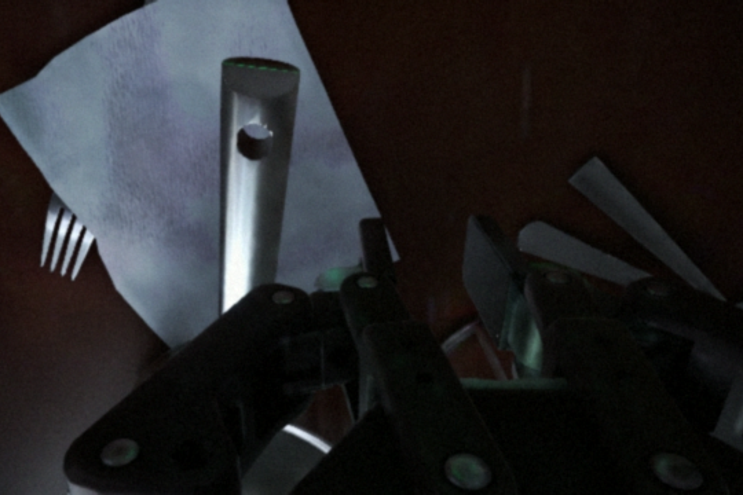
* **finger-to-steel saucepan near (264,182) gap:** 54 millimetres
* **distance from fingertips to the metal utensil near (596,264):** 184 millimetres
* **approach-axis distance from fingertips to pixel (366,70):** 128 millimetres
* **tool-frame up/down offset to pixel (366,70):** up by 29 millimetres
